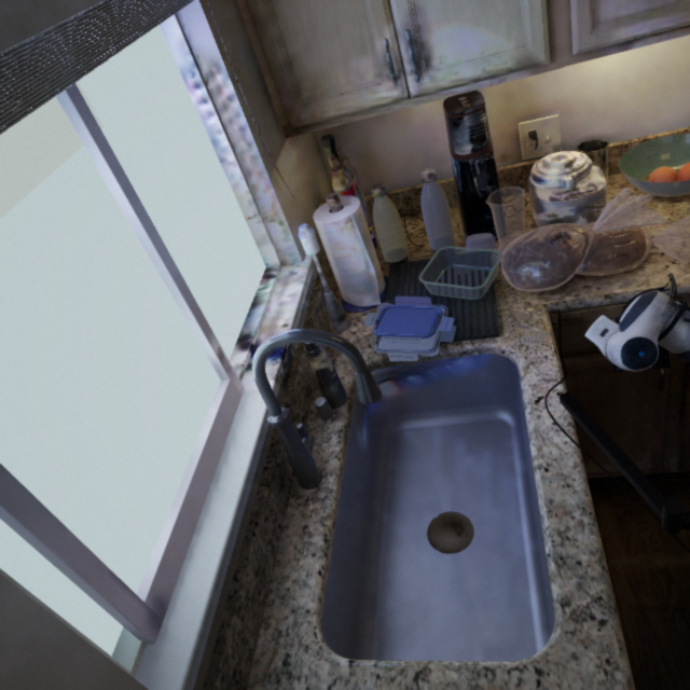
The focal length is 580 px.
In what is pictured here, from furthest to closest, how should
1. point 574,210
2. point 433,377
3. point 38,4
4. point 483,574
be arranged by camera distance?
point 574,210, point 433,377, point 483,574, point 38,4

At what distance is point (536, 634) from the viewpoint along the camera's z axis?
3.799 ft

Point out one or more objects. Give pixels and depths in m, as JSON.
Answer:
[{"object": "bagged brown bread", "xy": [562, 253], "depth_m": 1.488}, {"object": "blue container lid", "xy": [417, 314], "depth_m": 1.606}, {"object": "pale green bottle", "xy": [386, 233], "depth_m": 1.777}, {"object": "white paper towel roll", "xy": [346, 226], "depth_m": 1.589}, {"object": "glass dish", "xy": [441, 261], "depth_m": 1.744}]

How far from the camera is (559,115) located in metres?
1.84

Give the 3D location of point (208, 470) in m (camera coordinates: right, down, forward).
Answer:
(-0.260, 0.239, 1.110)

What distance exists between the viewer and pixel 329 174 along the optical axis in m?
2.06

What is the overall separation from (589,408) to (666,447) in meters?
0.33

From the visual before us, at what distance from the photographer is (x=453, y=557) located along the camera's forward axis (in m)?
1.33

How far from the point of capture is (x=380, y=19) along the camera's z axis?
142.6cm

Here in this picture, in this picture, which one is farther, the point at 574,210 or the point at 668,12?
the point at 574,210

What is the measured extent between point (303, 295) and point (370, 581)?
29.33 inches

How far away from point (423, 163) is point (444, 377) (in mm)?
830

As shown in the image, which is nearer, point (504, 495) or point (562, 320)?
point (504, 495)

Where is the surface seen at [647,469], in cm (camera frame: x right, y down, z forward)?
(99.8, 41.1, 192.5)

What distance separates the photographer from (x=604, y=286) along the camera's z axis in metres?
1.52

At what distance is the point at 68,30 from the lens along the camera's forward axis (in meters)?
0.85

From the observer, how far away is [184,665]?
2.805ft

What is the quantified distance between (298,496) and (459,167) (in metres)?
1.07
